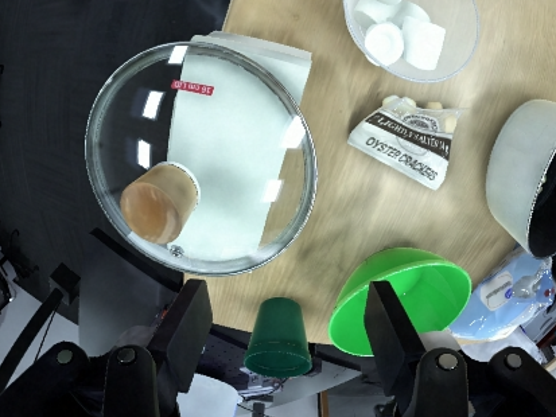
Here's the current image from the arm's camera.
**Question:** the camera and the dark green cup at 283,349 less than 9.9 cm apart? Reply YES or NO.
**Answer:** NO

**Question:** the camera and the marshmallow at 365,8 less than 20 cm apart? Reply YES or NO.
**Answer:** YES

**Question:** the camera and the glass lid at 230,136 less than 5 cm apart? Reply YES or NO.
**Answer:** NO

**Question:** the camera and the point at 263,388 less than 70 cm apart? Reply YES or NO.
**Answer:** YES

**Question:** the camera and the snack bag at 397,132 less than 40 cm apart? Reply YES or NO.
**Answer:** YES

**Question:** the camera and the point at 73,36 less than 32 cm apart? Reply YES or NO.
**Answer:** NO

